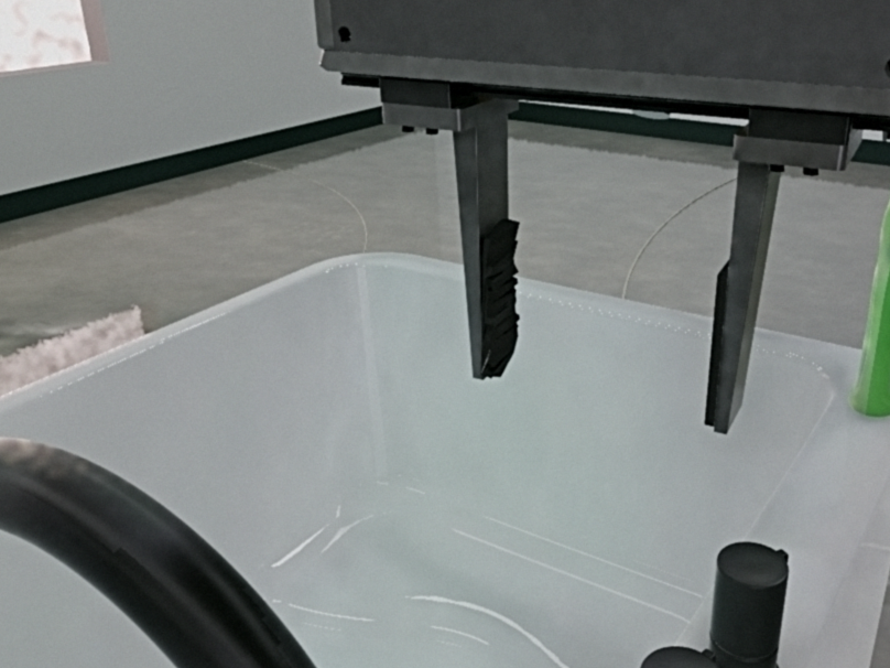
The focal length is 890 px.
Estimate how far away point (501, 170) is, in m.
0.274
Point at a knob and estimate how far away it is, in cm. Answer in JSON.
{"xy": [757, 616], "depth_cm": 48.2}
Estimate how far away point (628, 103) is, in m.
0.230
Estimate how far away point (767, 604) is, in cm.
48.0
